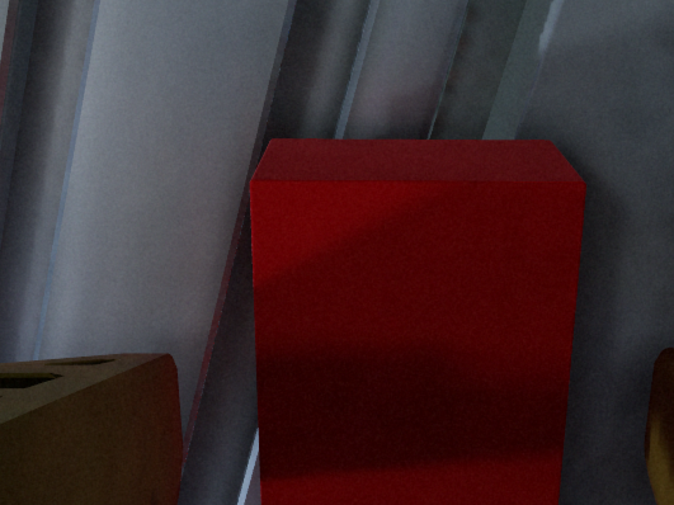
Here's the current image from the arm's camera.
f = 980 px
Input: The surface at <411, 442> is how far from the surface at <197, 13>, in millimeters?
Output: Looks like 53 mm.
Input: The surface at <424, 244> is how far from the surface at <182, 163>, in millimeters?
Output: Looks like 36 mm.
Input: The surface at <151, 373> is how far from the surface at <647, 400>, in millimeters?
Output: Looks like 68 mm.
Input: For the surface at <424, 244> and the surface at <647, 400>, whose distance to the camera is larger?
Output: The surface at <647, 400>, I'd say.
